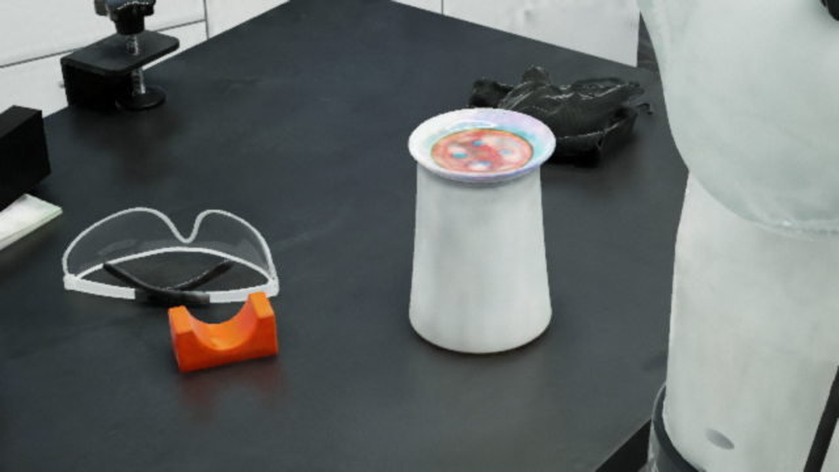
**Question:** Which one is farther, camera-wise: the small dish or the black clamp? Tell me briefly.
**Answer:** Probably the black clamp.

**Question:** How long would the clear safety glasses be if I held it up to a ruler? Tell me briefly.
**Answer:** Roughly 13.6 cm at its longest.

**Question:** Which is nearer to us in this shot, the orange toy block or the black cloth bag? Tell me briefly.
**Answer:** The closer one is the orange toy block.

